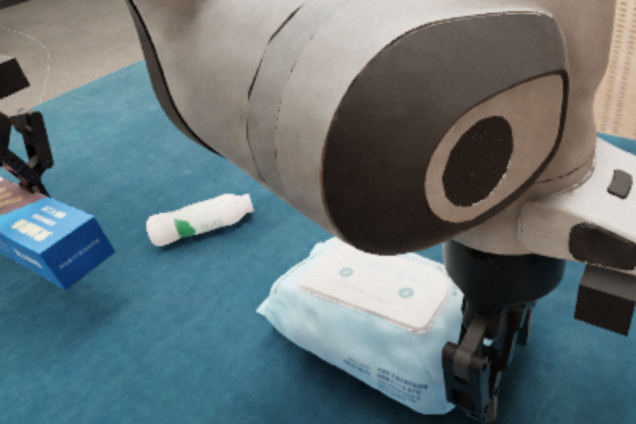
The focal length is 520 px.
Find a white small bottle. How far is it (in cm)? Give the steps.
Position in the image: (178, 219)
Opposite edges: (147, 233), (242, 204)
Size in pixels = sqrt((242 - 147)^2 + (233 - 204)^2) = 99 px
Real size: about 10.9 cm
Depth = focal length * real size / size in pixels = 520 * 10.9 / 99 = 57.3 cm
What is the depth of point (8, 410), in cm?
45.1
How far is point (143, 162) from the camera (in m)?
0.776
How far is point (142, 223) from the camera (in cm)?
65.2
